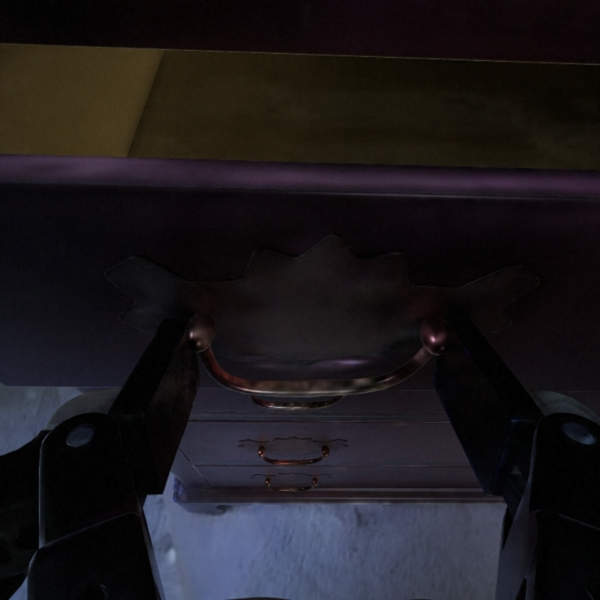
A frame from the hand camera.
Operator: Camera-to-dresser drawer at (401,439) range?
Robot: ~37.8 cm
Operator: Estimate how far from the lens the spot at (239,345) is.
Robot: ~12.2 cm
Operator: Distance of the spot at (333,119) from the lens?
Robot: ~23.3 cm
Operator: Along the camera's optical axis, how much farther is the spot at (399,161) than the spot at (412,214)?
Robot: ~13.7 cm
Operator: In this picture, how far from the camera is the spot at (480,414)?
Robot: ~8.7 cm
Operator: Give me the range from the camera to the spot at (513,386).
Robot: ~8.2 cm
